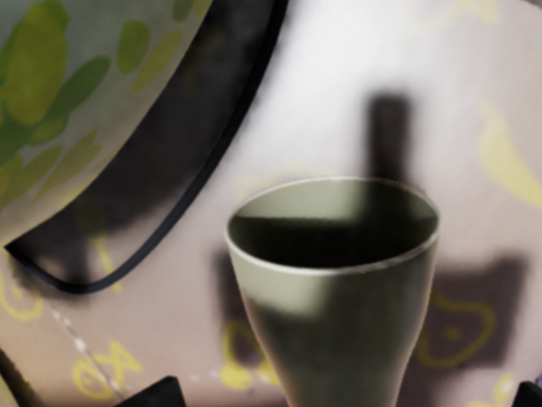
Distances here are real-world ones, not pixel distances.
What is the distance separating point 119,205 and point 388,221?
132mm

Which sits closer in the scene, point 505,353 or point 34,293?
point 505,353

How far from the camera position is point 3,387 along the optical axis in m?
0.249

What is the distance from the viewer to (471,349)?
185 millimetres

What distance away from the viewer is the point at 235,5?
0.522 feet

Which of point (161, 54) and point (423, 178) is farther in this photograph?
point (423, 178)

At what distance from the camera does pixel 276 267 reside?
0.110m

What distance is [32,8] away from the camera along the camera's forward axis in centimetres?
4.9

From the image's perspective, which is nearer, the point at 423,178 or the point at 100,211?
the point at 423,178

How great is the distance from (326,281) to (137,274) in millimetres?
135

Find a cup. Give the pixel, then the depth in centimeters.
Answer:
(344, 362), 12.0 centimeters

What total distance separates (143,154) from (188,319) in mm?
90

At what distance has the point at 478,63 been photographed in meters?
0.147

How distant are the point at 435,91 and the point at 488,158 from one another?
0.038 metres

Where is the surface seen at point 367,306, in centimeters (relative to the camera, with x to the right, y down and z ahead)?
(2.7, 2.9, 10.9)

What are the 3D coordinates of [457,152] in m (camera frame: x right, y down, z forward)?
(0.080, -0.024, 0.159)

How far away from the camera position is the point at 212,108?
0.174 metres

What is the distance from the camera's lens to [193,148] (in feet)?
0.593
